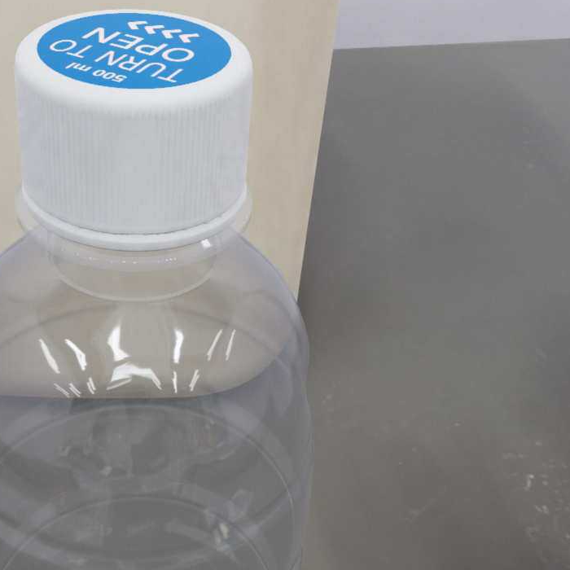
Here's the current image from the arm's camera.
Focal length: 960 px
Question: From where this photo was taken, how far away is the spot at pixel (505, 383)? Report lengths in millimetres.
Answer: approx. 395 mm

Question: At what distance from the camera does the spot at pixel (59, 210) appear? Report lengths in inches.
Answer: approx. 4.7 in

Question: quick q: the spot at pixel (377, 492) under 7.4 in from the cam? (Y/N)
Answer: N

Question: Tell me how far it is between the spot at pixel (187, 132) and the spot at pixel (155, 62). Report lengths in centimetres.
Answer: approx. 1.1 cm

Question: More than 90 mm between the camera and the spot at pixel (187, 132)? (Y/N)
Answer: Y

